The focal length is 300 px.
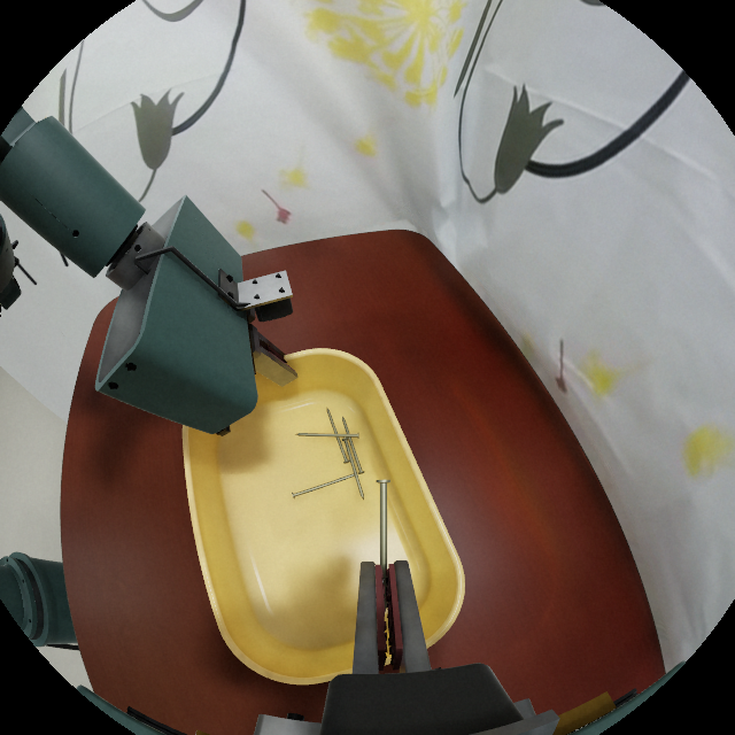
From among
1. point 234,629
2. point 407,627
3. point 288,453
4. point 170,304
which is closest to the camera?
point 407,627

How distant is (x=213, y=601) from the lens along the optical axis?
131 mm

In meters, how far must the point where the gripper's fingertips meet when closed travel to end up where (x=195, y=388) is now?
0.110

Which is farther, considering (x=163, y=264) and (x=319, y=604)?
(x=319, y=604)

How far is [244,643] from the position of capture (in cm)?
12.4

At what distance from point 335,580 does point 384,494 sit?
0.486ft

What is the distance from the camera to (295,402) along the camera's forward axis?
0.285 meters

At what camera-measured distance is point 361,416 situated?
279 millimetres

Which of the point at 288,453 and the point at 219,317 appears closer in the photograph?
the point at 219,317

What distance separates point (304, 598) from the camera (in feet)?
0.603

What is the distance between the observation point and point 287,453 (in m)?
0.258

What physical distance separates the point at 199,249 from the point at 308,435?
18.2cm

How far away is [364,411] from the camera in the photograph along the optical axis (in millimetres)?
275

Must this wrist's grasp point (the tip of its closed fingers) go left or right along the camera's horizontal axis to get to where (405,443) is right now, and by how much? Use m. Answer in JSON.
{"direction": "right", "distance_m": 0.021}

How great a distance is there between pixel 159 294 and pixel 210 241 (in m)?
0.093

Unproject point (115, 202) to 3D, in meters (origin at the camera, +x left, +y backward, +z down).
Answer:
(0.117, -0.089, -0.076)

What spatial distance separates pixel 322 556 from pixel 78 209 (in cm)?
27.4

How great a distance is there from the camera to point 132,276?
0.375 feet

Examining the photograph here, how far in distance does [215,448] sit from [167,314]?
17.6 centimetres

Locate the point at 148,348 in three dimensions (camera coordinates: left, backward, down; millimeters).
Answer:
(81, -90, -7)

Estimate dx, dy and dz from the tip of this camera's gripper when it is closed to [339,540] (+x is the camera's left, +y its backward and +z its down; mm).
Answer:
(29, -118, 59)

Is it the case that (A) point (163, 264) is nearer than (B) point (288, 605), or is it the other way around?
(A) point (163, 264)

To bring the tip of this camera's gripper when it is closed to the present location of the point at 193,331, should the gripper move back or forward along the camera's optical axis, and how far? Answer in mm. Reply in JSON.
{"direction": "forward", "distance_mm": 21}

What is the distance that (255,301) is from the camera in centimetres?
17.1

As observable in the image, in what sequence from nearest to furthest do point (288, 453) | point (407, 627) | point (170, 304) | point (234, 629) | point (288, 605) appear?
point (407, 627), point (170, 304), point (234, 629), point (288, 605), point (288, 453)

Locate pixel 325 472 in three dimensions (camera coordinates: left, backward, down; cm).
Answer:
(3.7, -25.0, 9.2)

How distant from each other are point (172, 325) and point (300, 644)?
238 mm
